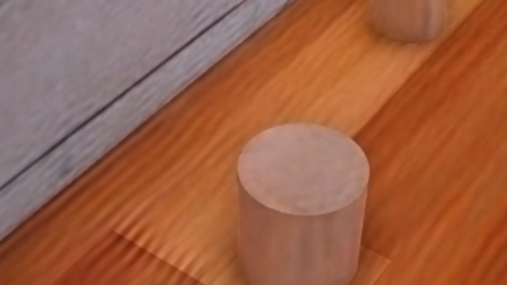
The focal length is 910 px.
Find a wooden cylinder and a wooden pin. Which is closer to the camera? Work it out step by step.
Wooden cylinder: at (305, 190), depth ≈ 19.2 cm
Wooden pin: at (408, 0), depth ≈ 27.1 cm
Comparison: 19.2 < 27.1
Closer to the camera: wooden cylinder
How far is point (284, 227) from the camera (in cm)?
19.1
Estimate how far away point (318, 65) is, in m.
0.272
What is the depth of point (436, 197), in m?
0.233
